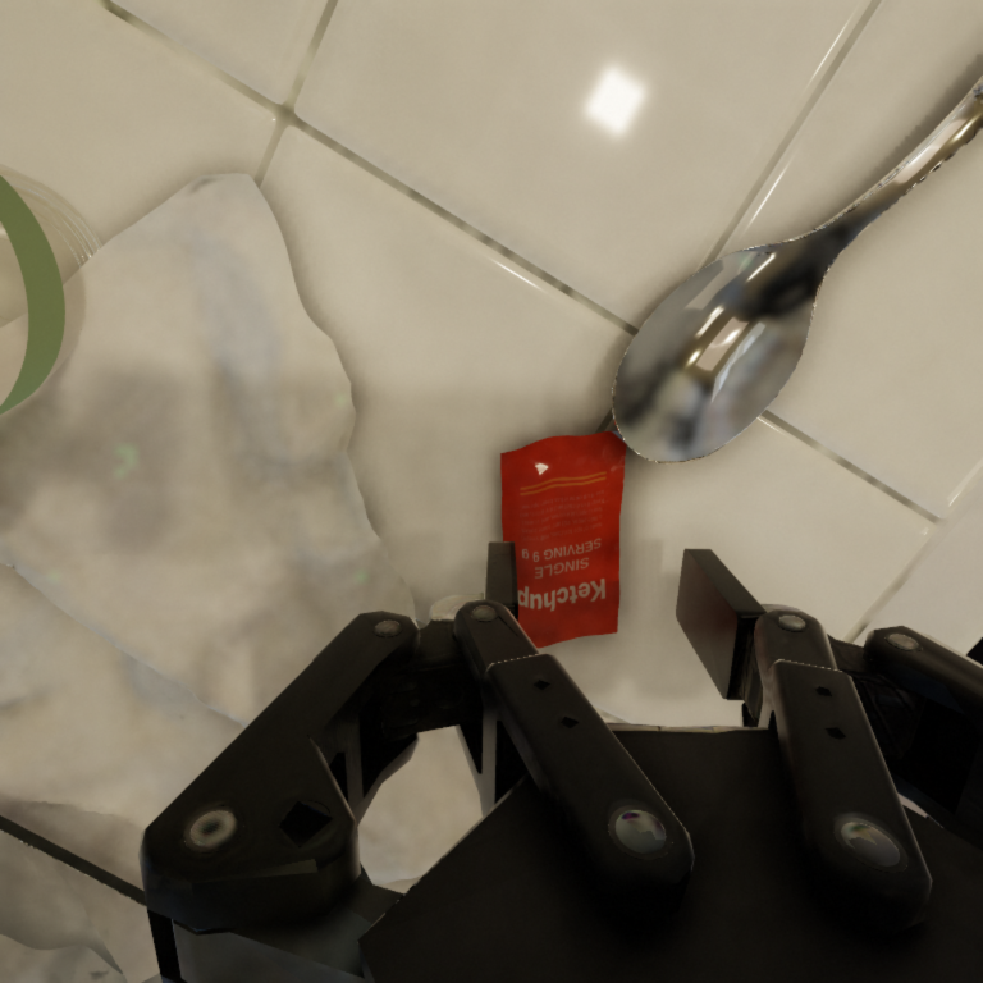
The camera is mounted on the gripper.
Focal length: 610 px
Input: Is moving up or moving down in the wrist cam view what aims the gripper at the metal utensil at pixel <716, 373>?
Output: Up.
Input: right shift needed to reach the metal utensil? Yes or no?
Output: Yes.
Input: Which way and how far, horizontally and vertically, to line the fingers up with point <549, 635>? A rough figure will do. Don't use digits.
Output: One centimetre to the left; three centimetres down.
Input: What's the left-right separation from the fingertips to point <385, 74>? A rough figure will do. Don't use digits.
Output: Five centimetres to the left.
Input: How far is point <969, 78> in front of your fingers, counting only the gripper's forward direction? A rough figure will do. Don't use digits.
Output: Two centimetres.
Input: How far past the fingertips, in the pointing direction, is point <385, 74>? A rough figure will do. Don't use digits.
Output: Two centimetres.
Input: how far left right up down to get on point <969, 78>
A rough figure will do. Don't use digits.
Output: Nine centimetres to the right; twelve centimetres up.
